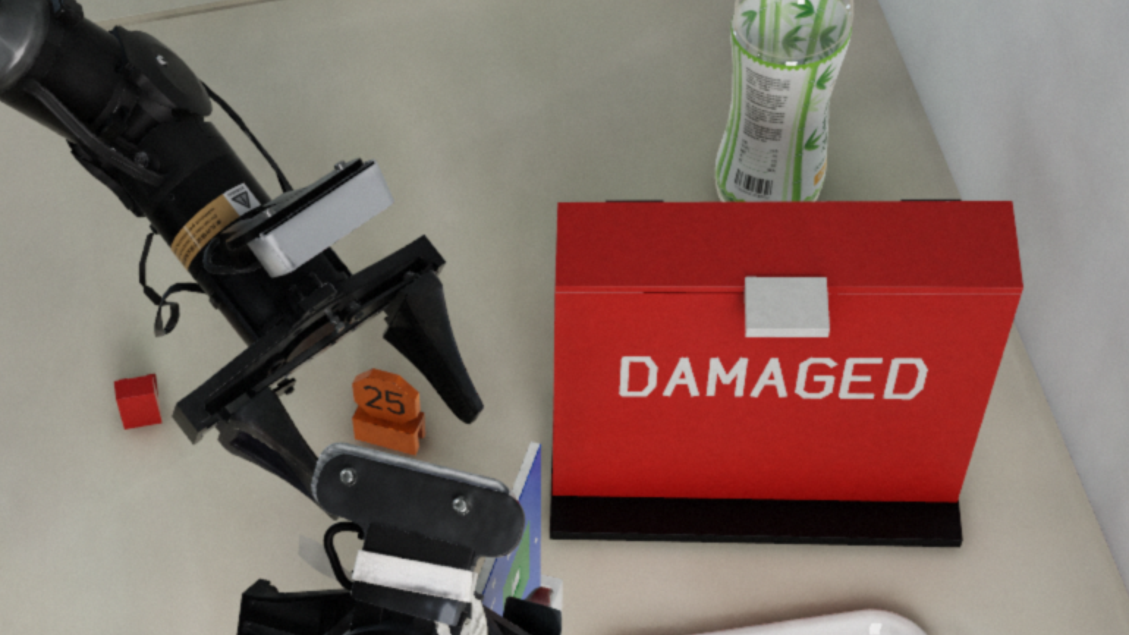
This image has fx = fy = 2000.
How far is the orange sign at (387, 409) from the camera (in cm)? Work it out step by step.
Actual size ≈ 4.2 cm
Edge pixels: (356, 402), (424, 419)
Size in the image = √((424 - 356)² + (419 - 402)²) = 70 px
Distance from the camera = focal length × actual size / size in the image = 2000 × 4.2 / 70 = 120.0 cm
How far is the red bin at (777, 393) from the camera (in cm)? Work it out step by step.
Actual size ≈ 23.0 cm
Edge pixels: (554, 365), (997, 374)
Size in the image = √((997 - 554)² + (374 - 365)²) = 443 px
Distance from the camera = focal length × actual size / size in the image = 2000 × 23.0 / 443 = 103.8 cm
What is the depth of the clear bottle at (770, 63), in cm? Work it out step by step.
Actual size ≈ 6.1 cm
Edge pixels: (733, 60), (838, 71)
Size in the image = √((838 - 733)² + (71 - 60)²) = 106 px
Distance from the camera = focal length × actual size / size in the image = 2000 × 6.1 / 106 = 115.1 cm
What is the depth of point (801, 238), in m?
1.021
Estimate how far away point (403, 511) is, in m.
0.740
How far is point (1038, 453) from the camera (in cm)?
116.8
